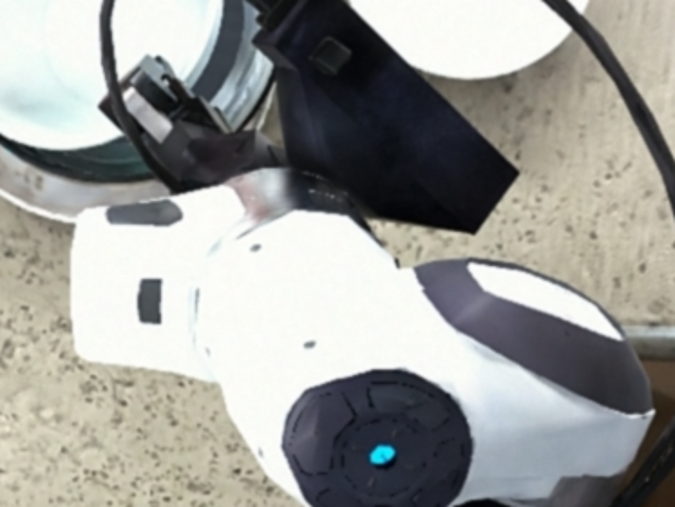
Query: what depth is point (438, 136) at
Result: 1.39 meters
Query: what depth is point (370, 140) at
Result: 1.37 meters
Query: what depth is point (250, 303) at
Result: 1.28 meters
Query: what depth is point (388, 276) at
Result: 1.29 meters
